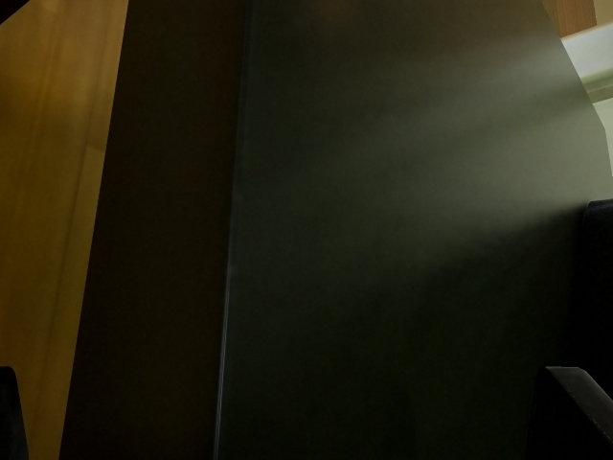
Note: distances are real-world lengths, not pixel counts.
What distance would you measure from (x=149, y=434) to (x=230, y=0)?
0.307 feet

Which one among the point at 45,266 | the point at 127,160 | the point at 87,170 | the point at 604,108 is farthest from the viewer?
the point at 604,108

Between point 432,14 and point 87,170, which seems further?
point 87,170

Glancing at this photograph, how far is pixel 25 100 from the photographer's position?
537mm

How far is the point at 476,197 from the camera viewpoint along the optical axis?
0.217 m

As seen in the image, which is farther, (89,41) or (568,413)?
(89,41)

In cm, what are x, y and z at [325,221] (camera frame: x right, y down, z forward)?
(0.4, -0.2, 12.8)

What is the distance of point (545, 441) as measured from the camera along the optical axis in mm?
86

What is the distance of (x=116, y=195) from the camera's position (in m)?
0.131

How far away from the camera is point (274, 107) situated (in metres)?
0.119

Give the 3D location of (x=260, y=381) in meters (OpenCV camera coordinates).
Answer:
(-0.009, 0.028, 0.102)

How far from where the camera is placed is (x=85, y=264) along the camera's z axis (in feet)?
1.835

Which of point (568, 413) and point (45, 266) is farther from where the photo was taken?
point (45, 266)

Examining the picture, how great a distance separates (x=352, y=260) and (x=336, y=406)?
1.39 inches

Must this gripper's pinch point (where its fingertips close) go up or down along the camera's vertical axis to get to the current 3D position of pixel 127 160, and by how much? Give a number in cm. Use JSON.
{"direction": "up", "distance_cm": 4.5}

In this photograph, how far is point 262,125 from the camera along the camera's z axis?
115 mm

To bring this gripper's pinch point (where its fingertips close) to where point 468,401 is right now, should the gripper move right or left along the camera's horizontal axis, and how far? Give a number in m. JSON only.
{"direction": "right", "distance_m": 0.058}

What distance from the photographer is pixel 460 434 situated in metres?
0.169

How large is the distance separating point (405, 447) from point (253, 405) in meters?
0.059

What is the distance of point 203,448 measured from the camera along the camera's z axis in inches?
3.66

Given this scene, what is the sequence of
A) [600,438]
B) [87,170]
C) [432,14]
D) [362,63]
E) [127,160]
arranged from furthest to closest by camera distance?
[87,170], [432,14], [362,63], [127,160], [600,438]

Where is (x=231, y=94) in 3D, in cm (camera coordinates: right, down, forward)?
(-1.6, -2.8, 11.4)

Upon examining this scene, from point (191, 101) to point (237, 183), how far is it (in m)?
0.028

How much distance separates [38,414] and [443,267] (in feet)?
1.505

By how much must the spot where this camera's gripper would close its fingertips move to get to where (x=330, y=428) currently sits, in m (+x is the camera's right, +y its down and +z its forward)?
(0.010, 0.015, 0.012)

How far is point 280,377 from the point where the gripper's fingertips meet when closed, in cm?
0.2
